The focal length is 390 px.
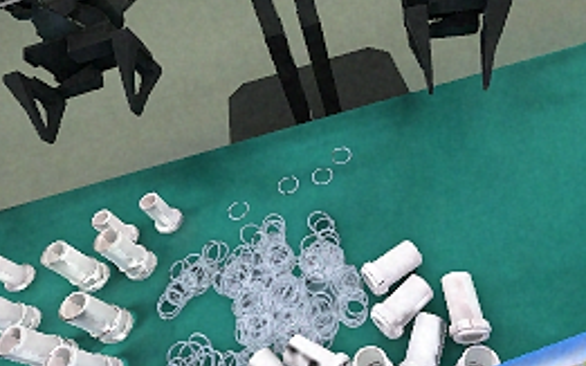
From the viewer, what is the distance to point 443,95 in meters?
0.468

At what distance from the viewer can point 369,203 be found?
0.408 m

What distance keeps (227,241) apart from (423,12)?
30.1 cm

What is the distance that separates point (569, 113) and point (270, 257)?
360 mm

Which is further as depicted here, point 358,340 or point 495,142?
point 495,142

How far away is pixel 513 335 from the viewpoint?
0.984 feet

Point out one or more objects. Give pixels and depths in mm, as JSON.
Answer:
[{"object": "white fitting", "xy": [385, 272], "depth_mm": 334}]

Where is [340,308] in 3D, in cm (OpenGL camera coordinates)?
(4.5, -11.2, -35.1)

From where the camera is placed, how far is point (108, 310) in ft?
1.252

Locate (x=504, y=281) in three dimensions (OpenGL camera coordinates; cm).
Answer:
(18.5, -8.5, -32.4)

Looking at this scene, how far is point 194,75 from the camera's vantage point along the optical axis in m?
2.037

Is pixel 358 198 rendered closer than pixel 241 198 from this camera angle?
Yes

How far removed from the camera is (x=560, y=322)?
29.5 centimetres

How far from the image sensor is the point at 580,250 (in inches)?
12.59

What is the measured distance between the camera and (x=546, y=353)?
14.2 centimetres

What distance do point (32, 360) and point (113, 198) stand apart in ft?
0.656

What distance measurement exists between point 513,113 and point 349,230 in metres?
0.234
